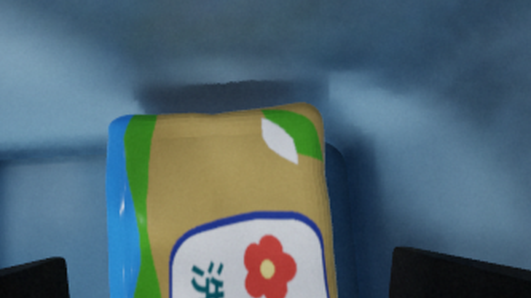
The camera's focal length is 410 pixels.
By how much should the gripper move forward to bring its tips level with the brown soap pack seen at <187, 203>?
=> approx. 25 mm
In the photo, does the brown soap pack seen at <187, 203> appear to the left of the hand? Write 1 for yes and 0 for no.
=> 1
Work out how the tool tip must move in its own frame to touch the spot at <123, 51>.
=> 27 mm to the left, then 48 mm up, then 27 mm forward
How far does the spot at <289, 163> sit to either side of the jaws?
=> 17 mm to the right
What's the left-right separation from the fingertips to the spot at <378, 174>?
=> 66 mm to the right
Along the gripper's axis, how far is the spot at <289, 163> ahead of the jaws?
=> approx. 30 mm
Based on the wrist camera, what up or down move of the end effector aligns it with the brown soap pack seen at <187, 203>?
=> 8 mm up
